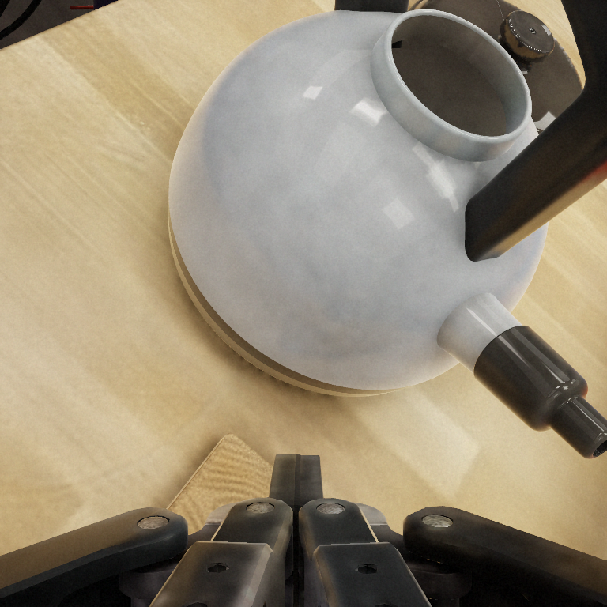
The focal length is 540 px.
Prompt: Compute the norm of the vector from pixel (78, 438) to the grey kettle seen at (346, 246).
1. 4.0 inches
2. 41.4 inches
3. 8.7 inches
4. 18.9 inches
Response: 1

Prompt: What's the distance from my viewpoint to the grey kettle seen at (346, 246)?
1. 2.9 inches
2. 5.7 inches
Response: 2

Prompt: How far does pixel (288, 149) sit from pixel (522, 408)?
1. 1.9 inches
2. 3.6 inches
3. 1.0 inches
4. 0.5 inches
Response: 2

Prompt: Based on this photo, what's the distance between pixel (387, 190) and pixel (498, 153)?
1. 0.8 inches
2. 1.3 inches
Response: 2

